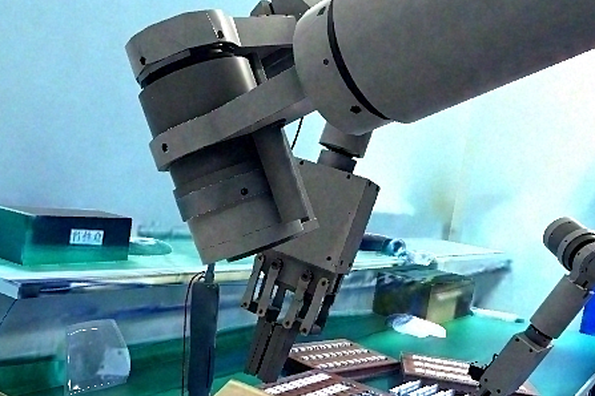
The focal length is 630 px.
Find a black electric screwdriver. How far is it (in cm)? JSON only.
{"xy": [205, 293], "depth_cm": 96.2}
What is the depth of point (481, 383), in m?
0.937
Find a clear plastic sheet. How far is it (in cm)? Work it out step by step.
Pixel: (108, 348)
Endpoints: (86, 321), (99, 389)
Size in pixels = √((99 - 86)² + (389 - 321)²) = 69 px
True size ≈ 12.9 cm
Depth = focal length · true size / size in pixels = 630 · 12.9 / 69 = 117.8 cm
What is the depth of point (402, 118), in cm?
28.0
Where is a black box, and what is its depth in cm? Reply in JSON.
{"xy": [111, 237], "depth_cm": 100.0}
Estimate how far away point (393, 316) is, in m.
2.054
